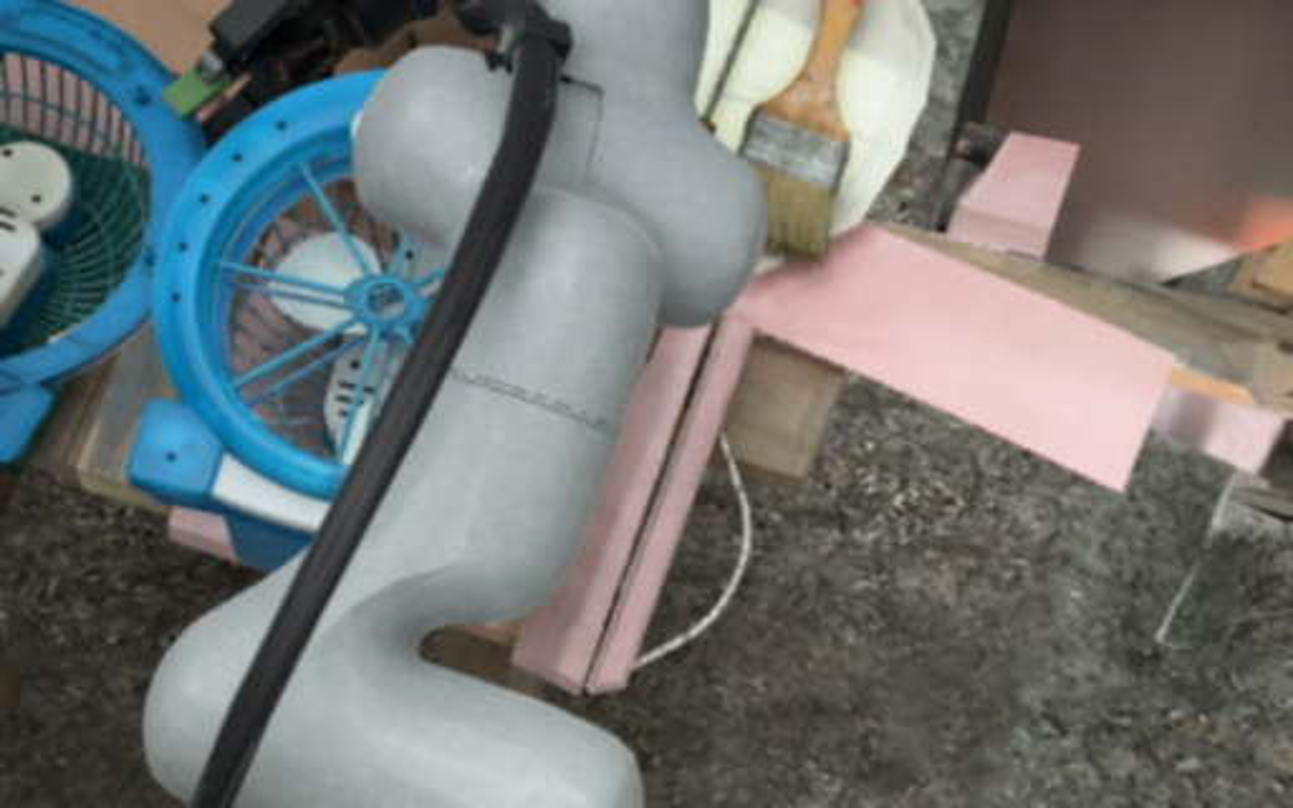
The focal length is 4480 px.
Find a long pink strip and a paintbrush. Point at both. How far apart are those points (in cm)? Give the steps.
Long pink strip: pixel (1114, 377), depth ≈ 283.8 cm
Paintbrush: pixel (791, 162), depth ≈ 283.0 cm
Gap across the image ≈ 24.6 cm
Depth gap = 283.8 − 283.0 = 0.8 cm
Straight-line distance = √(gap across the image² + depth gap²) = √(24.6² + 0.8²) = 24.6 cm
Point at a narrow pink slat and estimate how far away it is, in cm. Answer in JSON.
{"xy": [683, 473], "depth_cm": 274.9}
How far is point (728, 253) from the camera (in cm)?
233.9
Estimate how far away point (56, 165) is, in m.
2.794
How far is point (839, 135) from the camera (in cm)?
284.4
